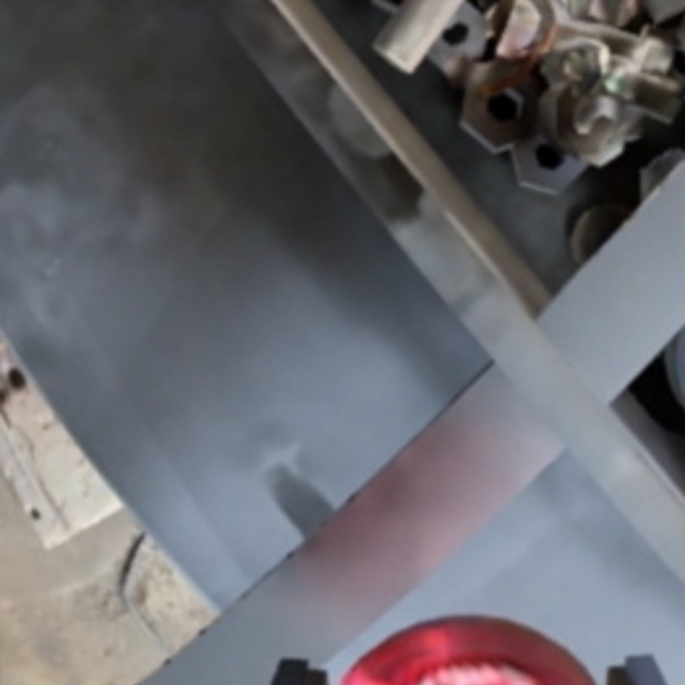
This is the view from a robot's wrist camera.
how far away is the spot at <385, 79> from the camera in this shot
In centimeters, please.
Approximately 17.8cm
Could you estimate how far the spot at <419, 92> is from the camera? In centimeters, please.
Approximately 17.7cm
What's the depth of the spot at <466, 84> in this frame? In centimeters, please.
Approximately 16.5cm
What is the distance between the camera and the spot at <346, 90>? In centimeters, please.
Approximately 13.8cm
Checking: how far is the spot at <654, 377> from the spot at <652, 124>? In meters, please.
Approximately 0.058m
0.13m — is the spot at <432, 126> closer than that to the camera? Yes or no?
No
